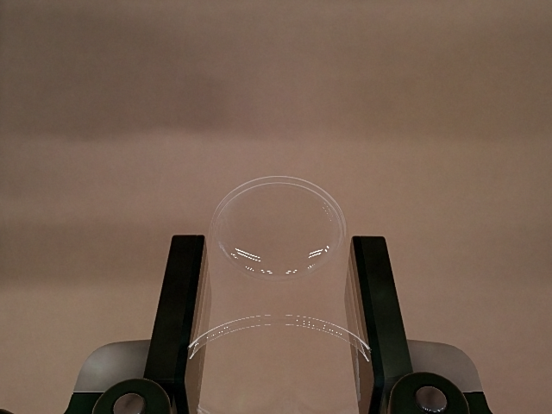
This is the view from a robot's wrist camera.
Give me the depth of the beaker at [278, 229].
113 millimetres

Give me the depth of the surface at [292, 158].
179 millimetres

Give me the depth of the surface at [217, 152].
177 millimetres

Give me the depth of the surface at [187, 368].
96 millimetres

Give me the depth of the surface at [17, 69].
157 millimetres

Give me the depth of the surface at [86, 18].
149 millimetres

